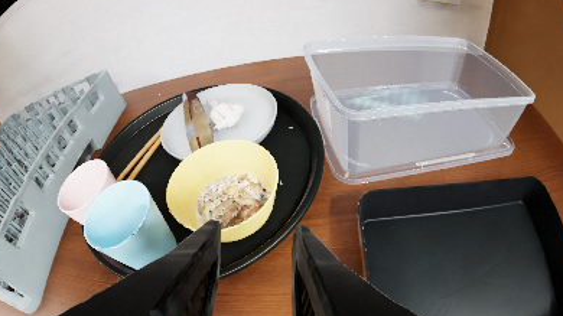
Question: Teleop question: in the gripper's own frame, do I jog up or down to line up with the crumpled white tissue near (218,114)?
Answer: down

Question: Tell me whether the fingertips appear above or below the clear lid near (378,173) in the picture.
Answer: below

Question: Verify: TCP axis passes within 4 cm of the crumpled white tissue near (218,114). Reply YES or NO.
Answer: NO

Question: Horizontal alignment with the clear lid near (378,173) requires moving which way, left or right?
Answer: right

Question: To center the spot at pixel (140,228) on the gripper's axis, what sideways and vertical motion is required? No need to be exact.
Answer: left by 10 cm, down by 6 cm

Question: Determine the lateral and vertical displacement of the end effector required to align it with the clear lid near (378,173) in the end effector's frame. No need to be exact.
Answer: right by 14 cm, down by 7 cm

